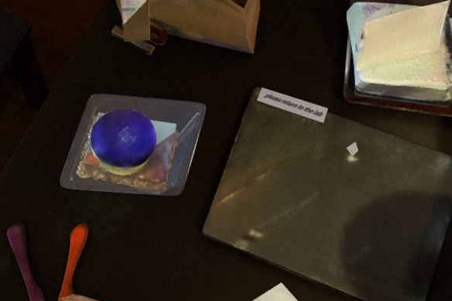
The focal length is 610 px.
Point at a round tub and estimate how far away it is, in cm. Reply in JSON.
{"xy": [123, 139], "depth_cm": 89.0}
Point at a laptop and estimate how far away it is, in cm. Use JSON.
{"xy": [298, 222], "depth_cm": 100.0}
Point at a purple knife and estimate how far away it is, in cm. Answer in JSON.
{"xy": [19, 234], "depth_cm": 95.0}
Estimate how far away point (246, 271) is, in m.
0.990
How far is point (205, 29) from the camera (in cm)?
99.8
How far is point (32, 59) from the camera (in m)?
1.520
